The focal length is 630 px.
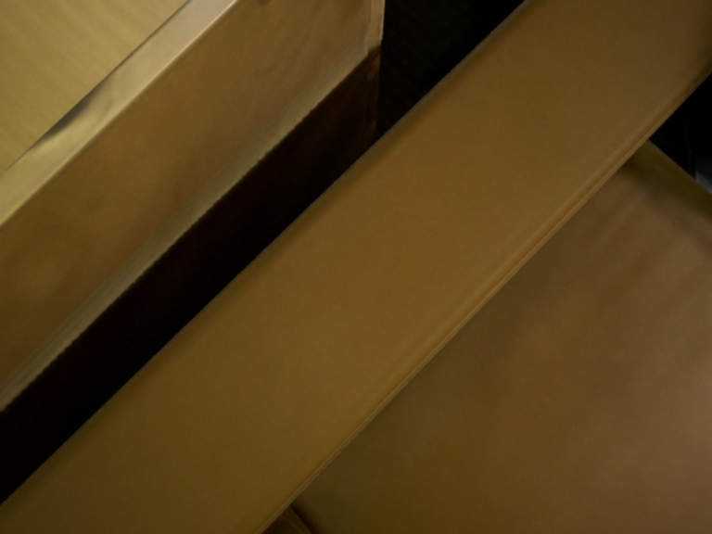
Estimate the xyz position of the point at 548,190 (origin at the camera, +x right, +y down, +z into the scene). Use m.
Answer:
(0.104, -0.041, 0.342)

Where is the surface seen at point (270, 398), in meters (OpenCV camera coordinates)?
(-0.045, 0.068, 0.329)

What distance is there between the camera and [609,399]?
55.4 cm

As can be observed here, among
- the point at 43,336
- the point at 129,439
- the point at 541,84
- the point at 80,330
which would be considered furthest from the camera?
the point at 80,330

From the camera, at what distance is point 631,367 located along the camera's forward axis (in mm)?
557

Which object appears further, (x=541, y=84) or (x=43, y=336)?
(x=43, y=336)

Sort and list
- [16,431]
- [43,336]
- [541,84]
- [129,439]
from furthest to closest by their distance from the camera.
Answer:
[16,431] → [43,336] → [541,84] → [129,439]

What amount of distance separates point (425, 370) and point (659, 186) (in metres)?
0.281

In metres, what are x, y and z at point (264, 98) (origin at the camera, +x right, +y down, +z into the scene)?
(-0.062, -0.114, 0.428)

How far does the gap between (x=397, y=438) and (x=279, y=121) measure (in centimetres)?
29.7

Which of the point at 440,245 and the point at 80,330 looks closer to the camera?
the point at 440,245

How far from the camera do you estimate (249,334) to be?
33.4cm

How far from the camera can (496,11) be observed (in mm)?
1098

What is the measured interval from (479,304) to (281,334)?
10.7cm

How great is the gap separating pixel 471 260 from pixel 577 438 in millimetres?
293

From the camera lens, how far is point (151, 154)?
364 mm

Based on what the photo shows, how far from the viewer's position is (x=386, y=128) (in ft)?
3.544

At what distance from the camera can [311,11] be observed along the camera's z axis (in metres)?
0.389

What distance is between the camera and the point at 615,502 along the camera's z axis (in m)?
0.538

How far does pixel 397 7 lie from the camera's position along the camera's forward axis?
1.116 m

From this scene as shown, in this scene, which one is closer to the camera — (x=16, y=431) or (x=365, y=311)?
(x=365, y=311)

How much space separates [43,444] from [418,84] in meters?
0.799

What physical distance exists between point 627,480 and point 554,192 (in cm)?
32.4
